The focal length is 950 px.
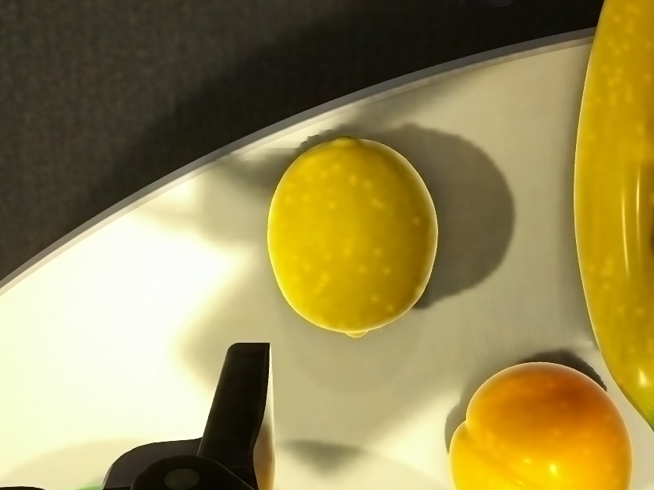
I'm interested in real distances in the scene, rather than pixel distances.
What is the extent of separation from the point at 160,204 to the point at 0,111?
811mm

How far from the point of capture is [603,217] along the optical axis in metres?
0.291

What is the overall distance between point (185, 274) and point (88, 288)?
1.39 inches

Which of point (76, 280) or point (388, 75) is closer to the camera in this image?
point (76, 280)

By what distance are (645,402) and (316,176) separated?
0.387ft

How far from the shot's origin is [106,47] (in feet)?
3.409

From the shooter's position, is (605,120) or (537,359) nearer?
(605,120)

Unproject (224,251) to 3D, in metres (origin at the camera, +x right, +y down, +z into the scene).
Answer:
(-0.036, 0.002, 0.331)

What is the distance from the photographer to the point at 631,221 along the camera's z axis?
287 millimetres

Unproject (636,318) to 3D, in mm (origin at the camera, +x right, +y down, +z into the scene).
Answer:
(93, 22, 287)

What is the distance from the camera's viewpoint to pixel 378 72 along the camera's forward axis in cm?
104.8

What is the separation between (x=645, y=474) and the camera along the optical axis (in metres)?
0.360

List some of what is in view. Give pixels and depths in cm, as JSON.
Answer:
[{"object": "yellow orange toy fruit", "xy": [532, 445], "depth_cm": 30.0}, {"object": "toy lemon", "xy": [335, 228], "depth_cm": 27.3}, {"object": "yellow toy banana", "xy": [645, 73], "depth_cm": 27.5}]

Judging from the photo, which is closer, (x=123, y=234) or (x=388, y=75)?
(x=123, y=234)

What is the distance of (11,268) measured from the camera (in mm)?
1126

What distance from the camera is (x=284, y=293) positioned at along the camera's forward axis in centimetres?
29.5

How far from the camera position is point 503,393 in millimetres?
315

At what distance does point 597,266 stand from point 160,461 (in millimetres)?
209
